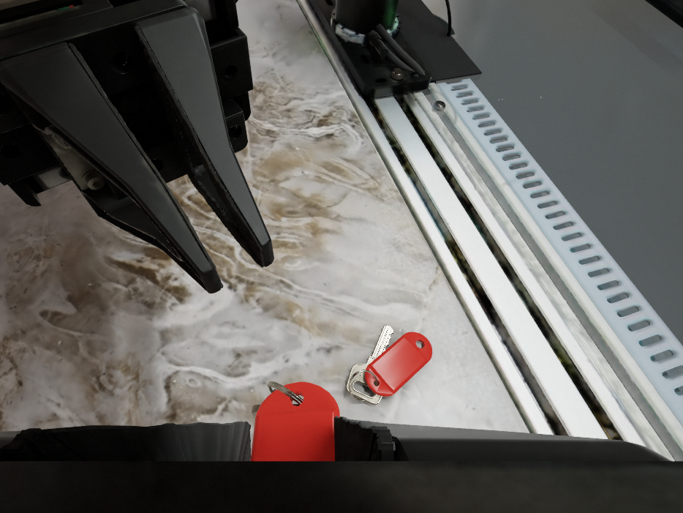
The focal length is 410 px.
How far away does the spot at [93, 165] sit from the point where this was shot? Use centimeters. 11.4cm
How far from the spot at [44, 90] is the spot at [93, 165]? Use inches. 0.9in
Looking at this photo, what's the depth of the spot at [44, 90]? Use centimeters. 10.8cm
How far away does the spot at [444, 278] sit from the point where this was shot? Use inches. 11.4in
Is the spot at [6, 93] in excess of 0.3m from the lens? no
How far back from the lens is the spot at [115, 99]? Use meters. 0.143m
